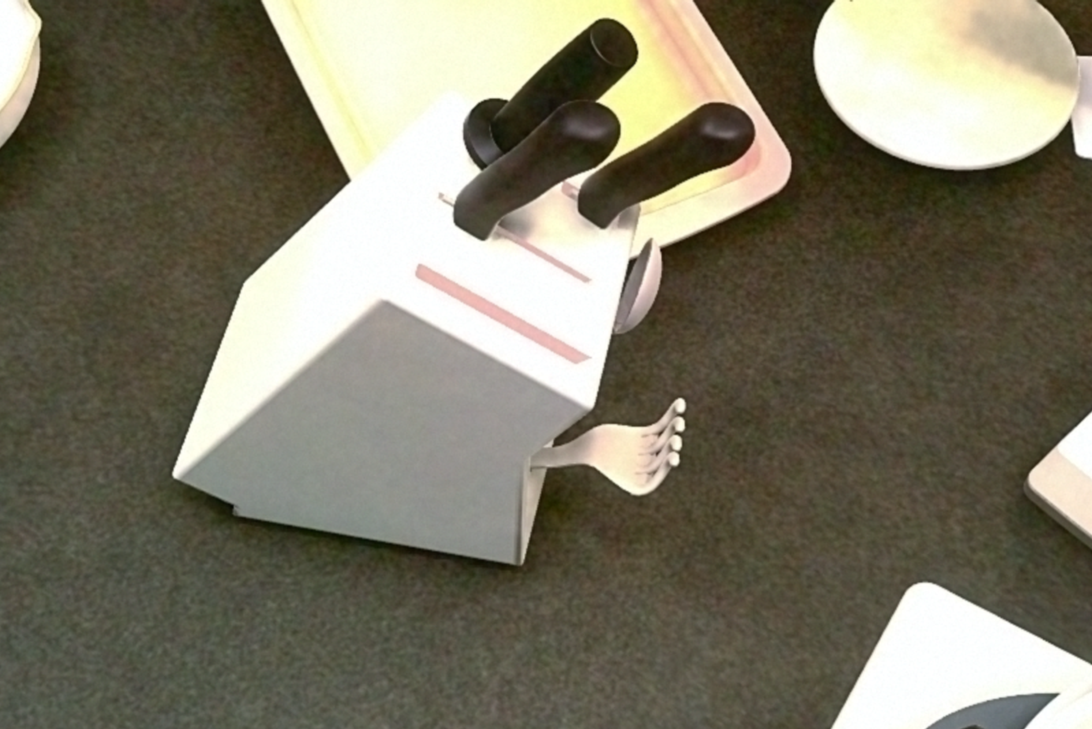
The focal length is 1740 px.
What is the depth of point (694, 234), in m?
0.612
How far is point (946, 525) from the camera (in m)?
0.559
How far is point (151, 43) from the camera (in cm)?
64.2
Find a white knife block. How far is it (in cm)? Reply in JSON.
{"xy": [321, 416], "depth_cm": 48.0}
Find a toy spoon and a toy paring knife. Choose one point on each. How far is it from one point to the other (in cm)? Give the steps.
Toy spoon: at (640, 305), depth: about 48.3 cm
Toy paring knife: at (671, 162), depth: about 44.4 cm
Gap in the image plane: about 3.5 cm
Depth gap = 48.3 - 44.4 = 3.9 cm
Total distance = sqrt(gap in the image plane^2 + depth gap^2) = sqrt(3.5^2 + 3.9^2) = 5.2 cm
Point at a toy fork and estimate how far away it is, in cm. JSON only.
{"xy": [611, 446], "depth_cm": 48.8}
